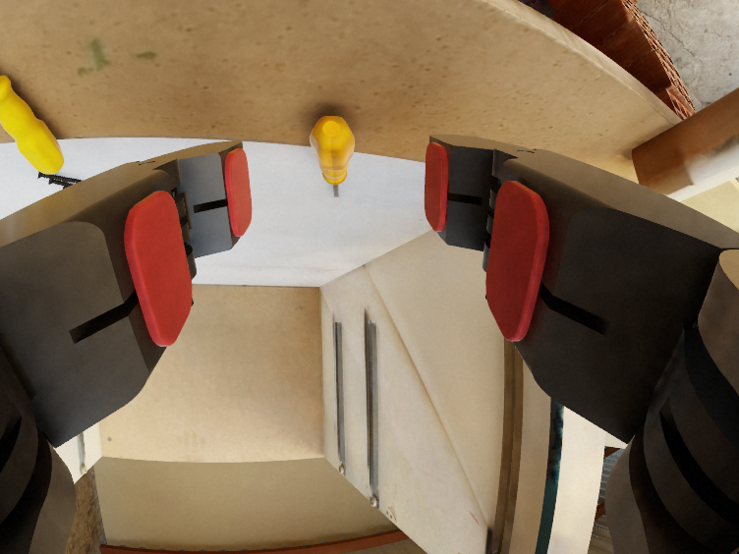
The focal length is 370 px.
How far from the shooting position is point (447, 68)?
0.513ft

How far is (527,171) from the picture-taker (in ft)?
0.251

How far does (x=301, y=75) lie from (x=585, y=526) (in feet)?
1.394

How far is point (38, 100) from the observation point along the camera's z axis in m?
0.123

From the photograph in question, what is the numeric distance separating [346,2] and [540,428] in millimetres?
360

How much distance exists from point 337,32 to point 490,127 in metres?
0.121

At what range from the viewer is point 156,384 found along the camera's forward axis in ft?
2.681

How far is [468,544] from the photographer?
37.1 centimetres

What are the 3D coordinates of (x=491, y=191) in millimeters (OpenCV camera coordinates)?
(40, -27, 113)

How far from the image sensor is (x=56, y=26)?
0.085 metres

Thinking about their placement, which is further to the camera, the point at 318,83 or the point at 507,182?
the point at 318,83

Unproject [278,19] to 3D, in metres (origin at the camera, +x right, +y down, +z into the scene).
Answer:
(-0.033, -0.103, 0.118)

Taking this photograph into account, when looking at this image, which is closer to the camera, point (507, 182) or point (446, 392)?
point (507, 182)

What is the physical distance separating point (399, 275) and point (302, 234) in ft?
0.589

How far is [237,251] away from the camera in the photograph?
23.10 inches

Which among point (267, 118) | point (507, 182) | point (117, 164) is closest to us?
point (507, 182)

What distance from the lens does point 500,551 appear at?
0.317 metres
